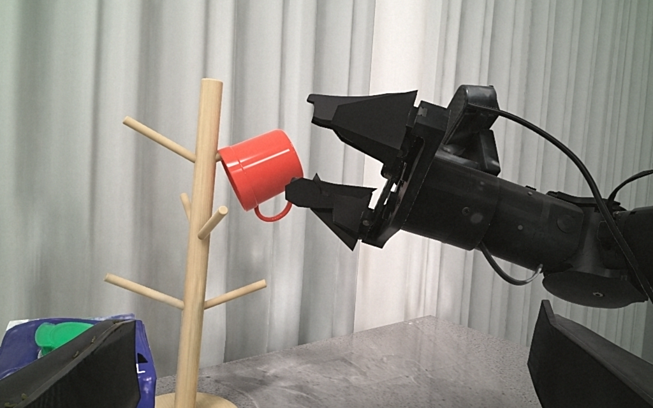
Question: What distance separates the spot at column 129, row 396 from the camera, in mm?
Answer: ~126mm

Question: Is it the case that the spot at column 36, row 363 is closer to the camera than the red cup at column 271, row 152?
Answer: yes

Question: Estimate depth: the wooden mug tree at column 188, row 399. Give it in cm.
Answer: ~53.9cm

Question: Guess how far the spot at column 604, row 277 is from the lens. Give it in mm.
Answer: ~330mm

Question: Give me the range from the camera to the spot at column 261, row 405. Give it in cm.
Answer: ~62.7cm

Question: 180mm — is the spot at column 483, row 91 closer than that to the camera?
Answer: no

